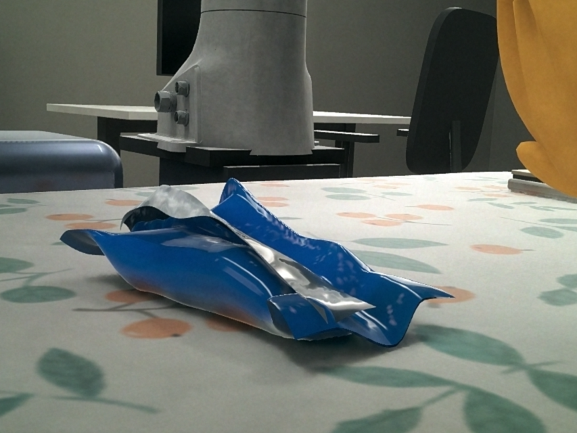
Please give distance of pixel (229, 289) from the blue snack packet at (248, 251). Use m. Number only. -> 0.013
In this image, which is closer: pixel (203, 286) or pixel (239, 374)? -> pixel (239, 374)
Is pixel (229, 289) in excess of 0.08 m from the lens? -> Yes.
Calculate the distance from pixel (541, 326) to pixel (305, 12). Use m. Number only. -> 0.592
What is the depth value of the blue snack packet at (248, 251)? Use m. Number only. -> 0.214
